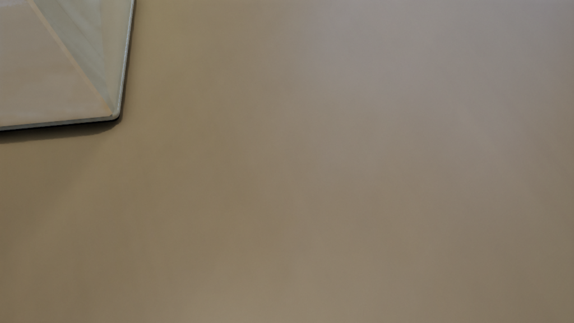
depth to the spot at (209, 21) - 24 cm
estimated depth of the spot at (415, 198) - 19 cm
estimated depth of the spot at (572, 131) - 20 cm
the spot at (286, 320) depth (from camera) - 16 cm
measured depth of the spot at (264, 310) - 16 cm
